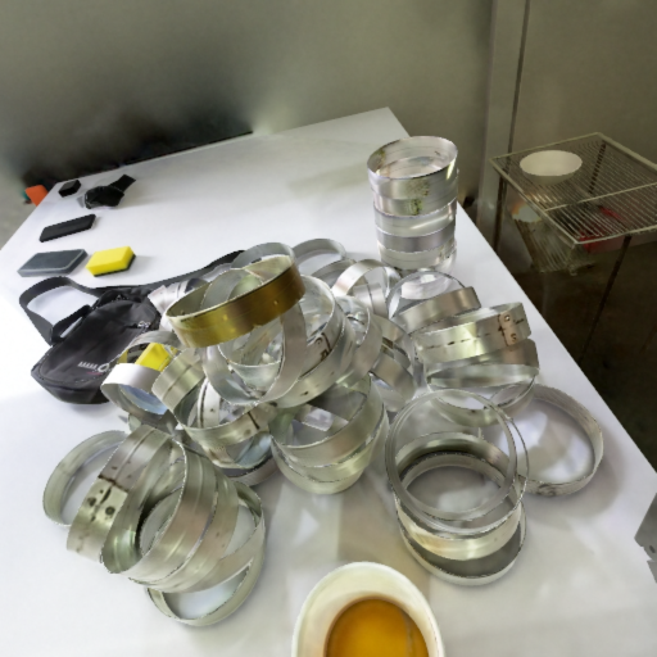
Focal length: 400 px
**Question:** Please give distance of the ring mold seen at <53, 490> from pixel <130, 139>. Answer in a sentence.
**Answer:** The distance of the ring mold seen at <53, 490> from pixel <130, 139> is about 1.27 meters.

**Question:** Tell me the distance from the viewpoint to the ring mold seen at <53, 490>. Answer in a sentence.
**Answer:** Seen from the camera, the ring mold seen at <53, 490> lies at a depth of 0.53 meters.

**Question:** Taking 2 meters as the threshold, is pixel <593, 67> beyond it from the camera?
**Answer:** no

